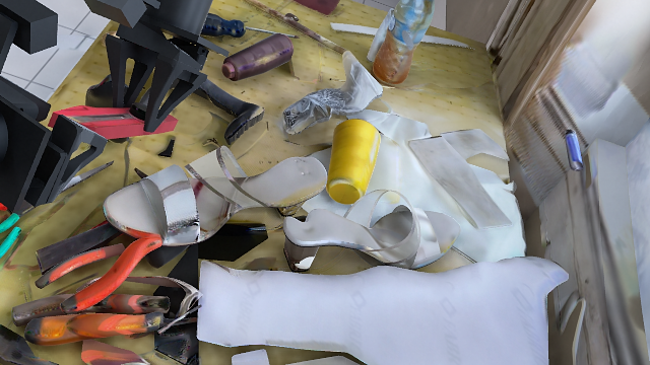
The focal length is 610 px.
camera to the orange pliers at (164,256) distance pls
[cm] A rough figure will do.

67 cm

Need depth of the water bottle at (415,15) from the camera. [cm] A rough figure will do.

97 cm

Depth reading at the maroon thread cone at (271,46) (cm)? A rough figure will do.

96 cm

How far back is the white sandal at (429,242) relative to point (228,298), as seen by the camera (cm)? A rough figure will do.

13 cm

whats closer to the camera point (431,41) or the white lining sheet at (456,306)

the white lining sheet at (456,306)

Not the pixel distance, the real one: how far is point (431,41) from point (228,298) (cm)? A rough figure will do.

75 cm

Check: point (527,287) nearer than 38 cm to camera?

no

